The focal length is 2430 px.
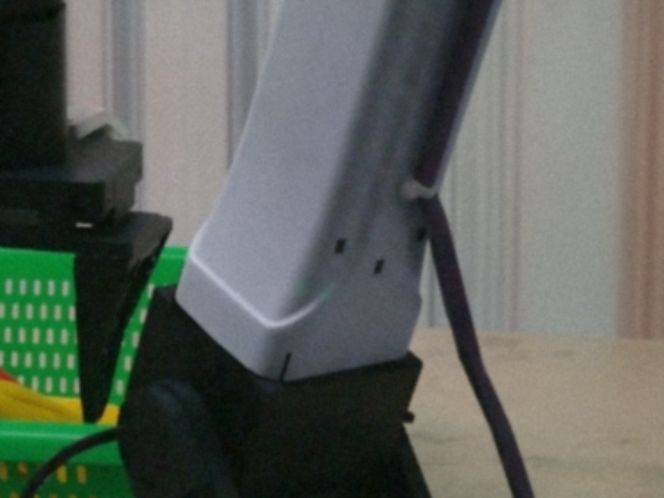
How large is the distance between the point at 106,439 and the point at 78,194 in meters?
0.123

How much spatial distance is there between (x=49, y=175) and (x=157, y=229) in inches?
2.05

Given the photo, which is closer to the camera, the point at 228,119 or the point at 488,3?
the point at 488,3

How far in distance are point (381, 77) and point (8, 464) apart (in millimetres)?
266

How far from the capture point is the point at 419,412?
4.336 ft

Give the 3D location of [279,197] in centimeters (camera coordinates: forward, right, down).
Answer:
(73.1, -1.6, -1.5)

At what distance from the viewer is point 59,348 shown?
1234 millimetres

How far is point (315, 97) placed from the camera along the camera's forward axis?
0.715m

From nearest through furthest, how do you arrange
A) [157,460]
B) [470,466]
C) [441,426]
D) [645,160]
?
[157,460] < [470,466] < [441,426] < [645,160]

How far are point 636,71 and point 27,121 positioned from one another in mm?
728

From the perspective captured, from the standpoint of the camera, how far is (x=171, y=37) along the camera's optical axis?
1606mm

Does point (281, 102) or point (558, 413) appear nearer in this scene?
point (281, 102)

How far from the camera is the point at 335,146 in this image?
71.2cm

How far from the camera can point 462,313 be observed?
0.767 metres

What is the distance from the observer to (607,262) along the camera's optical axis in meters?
1.555

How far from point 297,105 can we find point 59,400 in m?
0.443

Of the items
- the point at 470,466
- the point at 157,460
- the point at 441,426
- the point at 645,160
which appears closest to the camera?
the point at 157,460

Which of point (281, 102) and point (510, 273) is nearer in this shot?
point (281, 102)

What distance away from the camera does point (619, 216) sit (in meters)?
1.548

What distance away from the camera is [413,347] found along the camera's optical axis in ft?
4.860

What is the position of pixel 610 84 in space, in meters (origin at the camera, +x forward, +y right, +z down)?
(1.536, 0.175, -0.104)

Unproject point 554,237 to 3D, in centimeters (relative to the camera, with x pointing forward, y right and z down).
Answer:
(156.1, 14.3, -0.8)

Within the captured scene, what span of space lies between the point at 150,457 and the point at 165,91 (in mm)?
875
